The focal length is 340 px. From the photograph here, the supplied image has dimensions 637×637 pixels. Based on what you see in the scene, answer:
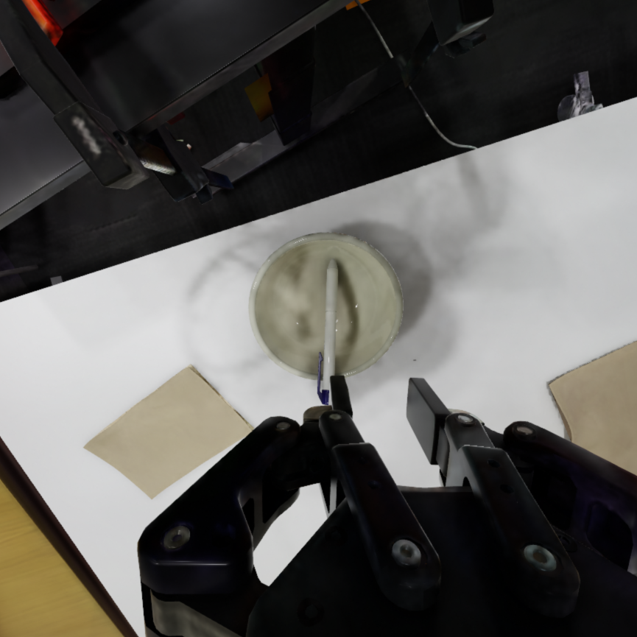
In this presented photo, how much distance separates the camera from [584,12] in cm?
85.4

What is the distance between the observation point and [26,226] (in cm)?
99.5

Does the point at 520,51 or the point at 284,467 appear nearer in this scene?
the point at 284,467

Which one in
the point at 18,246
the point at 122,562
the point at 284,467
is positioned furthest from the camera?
the point at 18,246

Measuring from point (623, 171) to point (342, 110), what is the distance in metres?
0.699

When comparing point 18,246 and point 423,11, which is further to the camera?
point 18,246

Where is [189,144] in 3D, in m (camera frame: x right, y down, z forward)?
(-0.367, -0.495, 0.928)

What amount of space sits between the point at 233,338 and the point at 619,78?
4.115 ft

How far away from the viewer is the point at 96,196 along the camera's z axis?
3.189 ft

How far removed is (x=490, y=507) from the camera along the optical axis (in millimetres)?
79

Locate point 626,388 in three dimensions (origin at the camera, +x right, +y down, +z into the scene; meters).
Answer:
(0.339, 0.076, 0.384)

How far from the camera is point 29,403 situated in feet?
1.242

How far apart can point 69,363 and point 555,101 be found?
4.131 ft

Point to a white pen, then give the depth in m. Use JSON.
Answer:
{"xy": [331, 327], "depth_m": 0.302}

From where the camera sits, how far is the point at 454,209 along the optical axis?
0.319 meters

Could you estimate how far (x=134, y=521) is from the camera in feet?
1.439

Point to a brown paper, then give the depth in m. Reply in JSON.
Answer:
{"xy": [171, 442], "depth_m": 0.395}

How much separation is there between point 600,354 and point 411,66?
1.178 ft

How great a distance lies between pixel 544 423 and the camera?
0.402 metres
